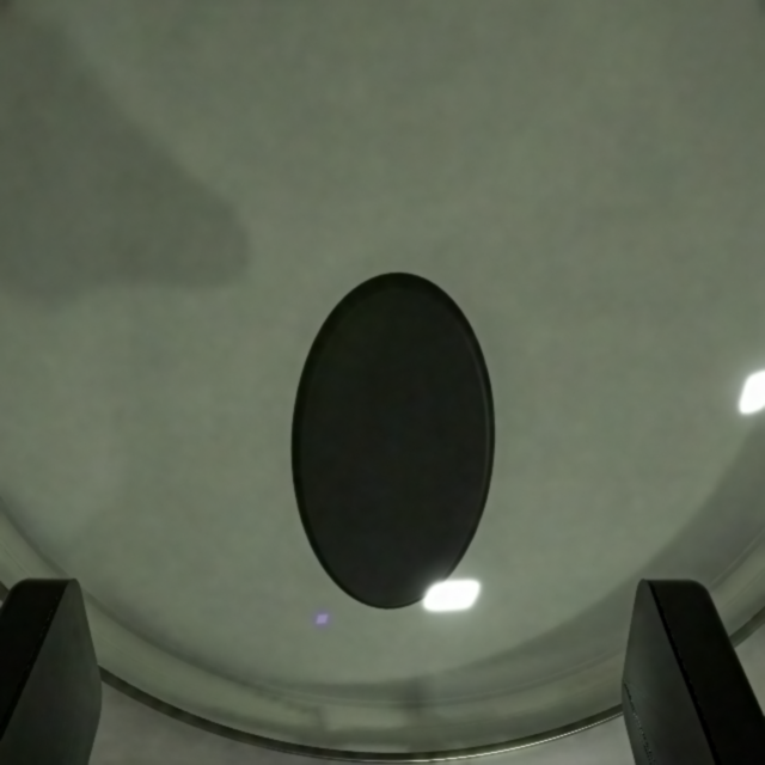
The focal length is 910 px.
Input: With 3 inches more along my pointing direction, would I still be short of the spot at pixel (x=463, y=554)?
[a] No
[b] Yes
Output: [a]
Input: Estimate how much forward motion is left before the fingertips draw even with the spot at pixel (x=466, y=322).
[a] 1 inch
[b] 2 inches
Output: [b]
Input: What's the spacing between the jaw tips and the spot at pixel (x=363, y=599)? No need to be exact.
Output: 2 inches.
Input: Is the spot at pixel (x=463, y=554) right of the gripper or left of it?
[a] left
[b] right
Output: [b]
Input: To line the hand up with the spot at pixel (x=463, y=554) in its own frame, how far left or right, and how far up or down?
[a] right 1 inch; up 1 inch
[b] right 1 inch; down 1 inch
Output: [b]
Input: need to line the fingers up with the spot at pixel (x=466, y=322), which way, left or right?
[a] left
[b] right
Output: [b]
